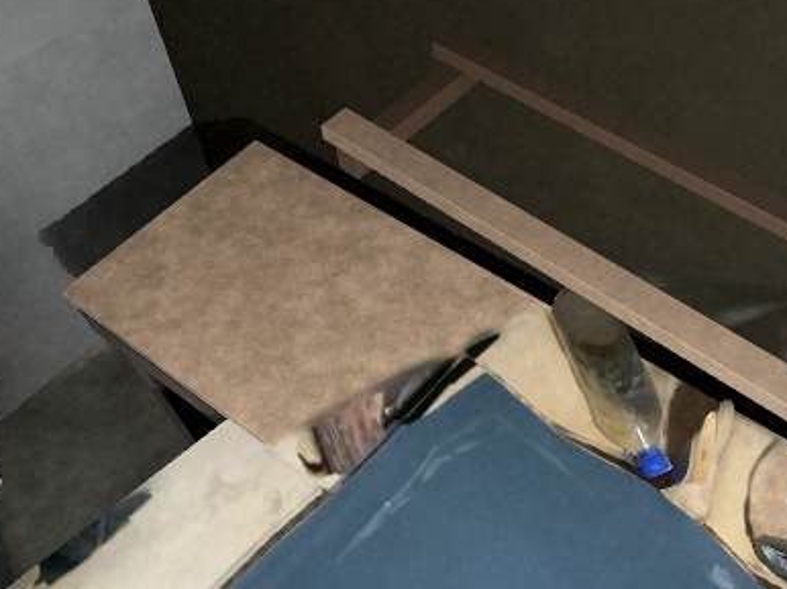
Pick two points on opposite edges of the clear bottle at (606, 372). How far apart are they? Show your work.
Physical size ≈ 7.6 cm
Opposite edges: (582, 385), (640, 356)
Size in the image = √((640 - 582)² + (385 - 356)²) = 65 px
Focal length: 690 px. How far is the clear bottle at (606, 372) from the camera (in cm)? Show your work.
Distance from the camera = focal length · physical size / size in the image = 690 · 7.6 / 65 = 80.7 cm
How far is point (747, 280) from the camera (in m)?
0.824
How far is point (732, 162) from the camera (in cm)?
72.5
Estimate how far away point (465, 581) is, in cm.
74.5
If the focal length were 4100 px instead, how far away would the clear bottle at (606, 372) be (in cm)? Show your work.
Distance from the camera = focal length · physical size / size in the image = 4100 · 7.6 / 65 = 479.4 cm
